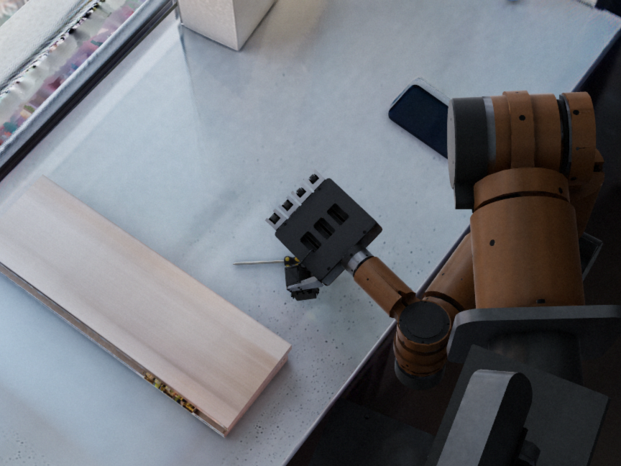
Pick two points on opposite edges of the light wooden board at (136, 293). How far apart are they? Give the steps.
True size ≈ 18.0 cm
Endpoints: (99, 345), (163, 257)
Apparent size = √((163 - 99)² + (345 - 257)²) = 109 px
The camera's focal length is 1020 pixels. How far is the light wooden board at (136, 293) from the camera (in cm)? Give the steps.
Depth = focal length × true size / apparent size = 1020 × 18.0 / 109 = 168.4 cm
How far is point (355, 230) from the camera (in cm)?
156.1
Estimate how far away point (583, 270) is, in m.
1.555
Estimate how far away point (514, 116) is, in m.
1.300
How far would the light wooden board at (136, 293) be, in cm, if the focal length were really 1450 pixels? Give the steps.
Depth = focal length × true size / apparent size = 1450 × 18.0 / 109 = 239.4 cm
